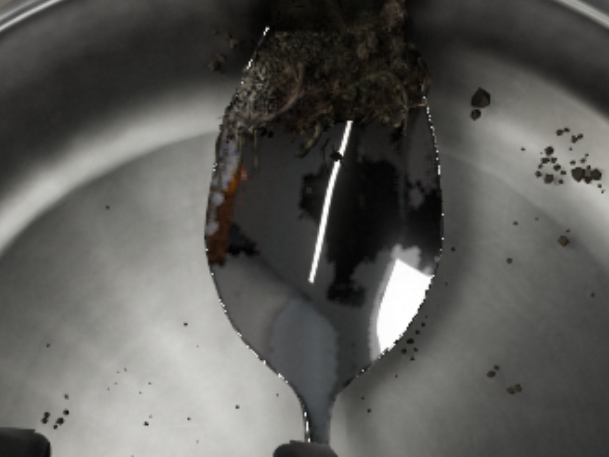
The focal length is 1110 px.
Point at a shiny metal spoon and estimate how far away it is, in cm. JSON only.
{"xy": [314, 238], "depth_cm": 19.3}
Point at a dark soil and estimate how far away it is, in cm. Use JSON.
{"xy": [372, 67], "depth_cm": 17.7}
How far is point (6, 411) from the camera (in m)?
0.198
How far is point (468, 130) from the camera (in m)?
0.192
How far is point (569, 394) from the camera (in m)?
0.197
